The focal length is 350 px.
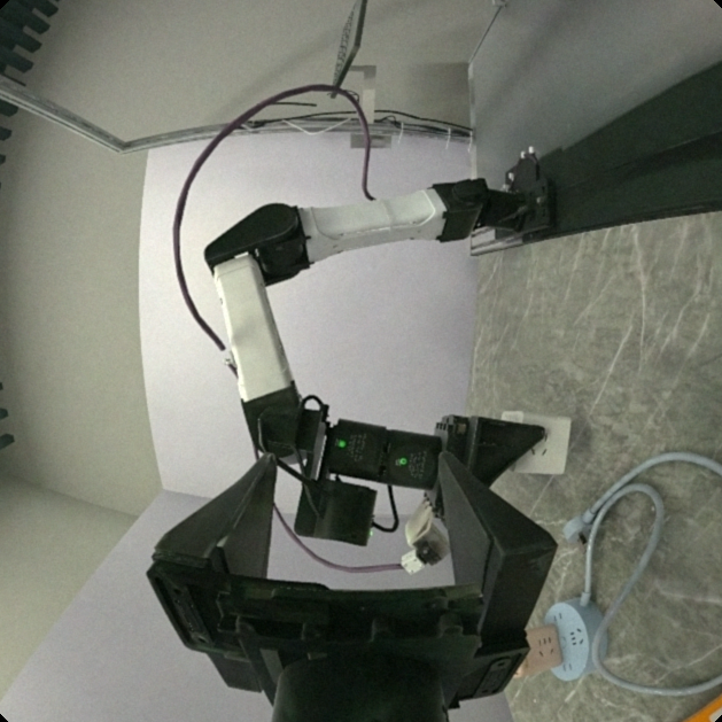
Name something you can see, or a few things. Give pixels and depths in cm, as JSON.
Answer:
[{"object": "white cube plug", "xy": [541, 462], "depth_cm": 29.9}, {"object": "light blue plug", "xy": [577, 525], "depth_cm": 28.9}]

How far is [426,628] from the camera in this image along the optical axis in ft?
0.27

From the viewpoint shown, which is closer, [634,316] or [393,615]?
[393,615]

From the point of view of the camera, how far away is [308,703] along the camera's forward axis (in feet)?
0.20

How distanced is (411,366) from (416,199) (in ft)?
1.56

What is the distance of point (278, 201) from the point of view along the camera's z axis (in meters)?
0.76

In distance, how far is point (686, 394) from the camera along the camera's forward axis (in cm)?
19.4

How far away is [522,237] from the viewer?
19.84 inches

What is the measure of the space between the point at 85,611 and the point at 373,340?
928mm

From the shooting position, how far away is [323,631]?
7.7 centimetres

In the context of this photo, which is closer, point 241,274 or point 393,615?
point 393,615

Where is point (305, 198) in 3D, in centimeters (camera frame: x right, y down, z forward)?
(-13.1, -38.8, 76.0)

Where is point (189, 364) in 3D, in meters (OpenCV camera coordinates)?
(-0.452, 0.009, 0.844)

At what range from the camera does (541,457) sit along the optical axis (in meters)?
0.30

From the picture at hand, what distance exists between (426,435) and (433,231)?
0.29 meters

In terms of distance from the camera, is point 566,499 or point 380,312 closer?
point 566,499

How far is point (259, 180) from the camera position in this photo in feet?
2.45

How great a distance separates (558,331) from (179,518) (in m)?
0.99
